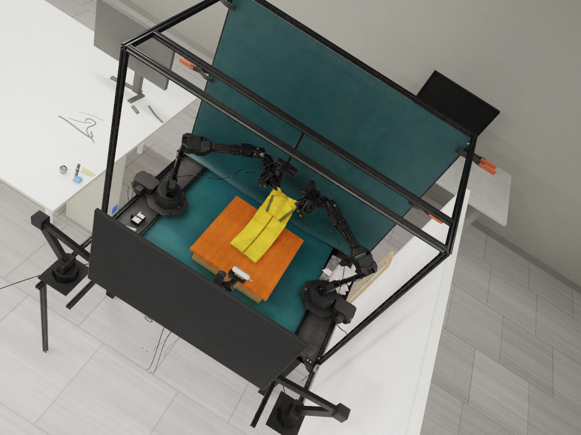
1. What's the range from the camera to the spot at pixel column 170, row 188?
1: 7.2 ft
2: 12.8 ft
1
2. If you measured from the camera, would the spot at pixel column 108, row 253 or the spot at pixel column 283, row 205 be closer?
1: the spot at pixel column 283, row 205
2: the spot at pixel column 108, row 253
2
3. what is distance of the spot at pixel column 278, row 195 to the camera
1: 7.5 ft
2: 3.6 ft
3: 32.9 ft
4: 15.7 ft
1
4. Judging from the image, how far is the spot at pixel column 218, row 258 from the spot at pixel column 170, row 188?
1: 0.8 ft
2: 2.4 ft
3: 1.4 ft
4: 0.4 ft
3
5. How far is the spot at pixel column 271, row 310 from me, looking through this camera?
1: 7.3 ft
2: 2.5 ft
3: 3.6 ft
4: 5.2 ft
1
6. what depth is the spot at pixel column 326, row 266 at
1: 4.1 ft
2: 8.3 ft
2
